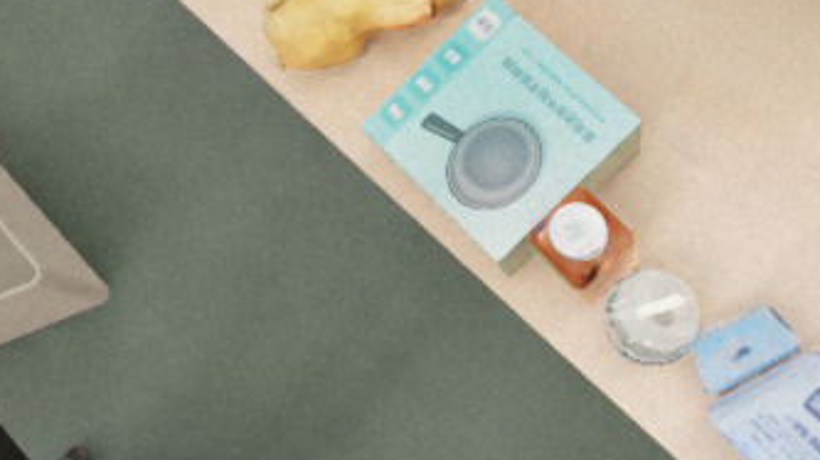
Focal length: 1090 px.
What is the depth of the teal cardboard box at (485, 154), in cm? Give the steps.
Actual span ≈ 15.0 cm
Opposite edges: (435, 204), (576, 64)
Span in pixels = √((576 - 435)² + (204 - 64)²) = 199 px
Depth = focal length × actual span / span in pixels = 1090 × 15.0 / 199 = 82.2 cm
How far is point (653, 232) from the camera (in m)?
0.867
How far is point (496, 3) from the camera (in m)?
0.857
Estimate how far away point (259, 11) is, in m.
1.025
